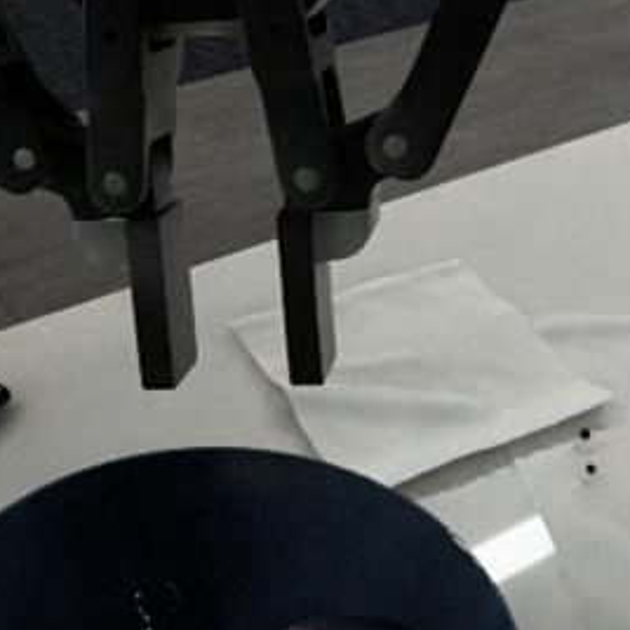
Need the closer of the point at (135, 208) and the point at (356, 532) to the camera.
The nearer one is the point at (135, 208).

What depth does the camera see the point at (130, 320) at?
Maybe 645 mm.

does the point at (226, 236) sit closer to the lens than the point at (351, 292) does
No.

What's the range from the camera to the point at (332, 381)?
Roughly 614 mm.

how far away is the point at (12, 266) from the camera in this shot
Roughly 2100 mm.

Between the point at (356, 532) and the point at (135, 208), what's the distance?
I get 208 mm.

